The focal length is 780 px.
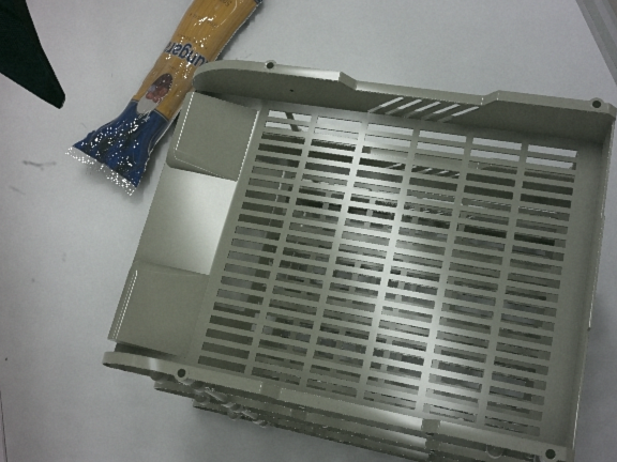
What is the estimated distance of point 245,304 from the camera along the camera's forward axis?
569mm

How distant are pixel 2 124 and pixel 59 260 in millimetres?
199

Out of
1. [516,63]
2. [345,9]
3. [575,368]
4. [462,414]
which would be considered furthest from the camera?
[345,9]

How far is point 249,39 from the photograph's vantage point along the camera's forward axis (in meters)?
0.917

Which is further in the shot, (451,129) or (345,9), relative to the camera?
(345,9)

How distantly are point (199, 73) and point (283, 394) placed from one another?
261 mm

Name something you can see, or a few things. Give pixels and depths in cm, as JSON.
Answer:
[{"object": "pasta bag", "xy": [160, 85], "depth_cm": 87.2}]

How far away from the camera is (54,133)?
91.4 centimetres

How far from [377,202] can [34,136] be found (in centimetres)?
42.0

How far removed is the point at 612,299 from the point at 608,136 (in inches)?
9.92

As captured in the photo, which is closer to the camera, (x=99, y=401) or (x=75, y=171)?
(x=99, y=401)

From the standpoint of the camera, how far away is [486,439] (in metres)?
0.468

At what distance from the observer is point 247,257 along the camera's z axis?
69.7cm

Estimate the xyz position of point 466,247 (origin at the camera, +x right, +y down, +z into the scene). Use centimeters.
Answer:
(11.2, 1.2, 55.7)

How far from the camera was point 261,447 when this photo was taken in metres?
0.746

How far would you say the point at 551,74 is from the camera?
0.836 m

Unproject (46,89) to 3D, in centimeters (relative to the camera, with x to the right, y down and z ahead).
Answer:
(-17.7, -9.6, 53.0)

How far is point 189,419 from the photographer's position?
76.7 cm
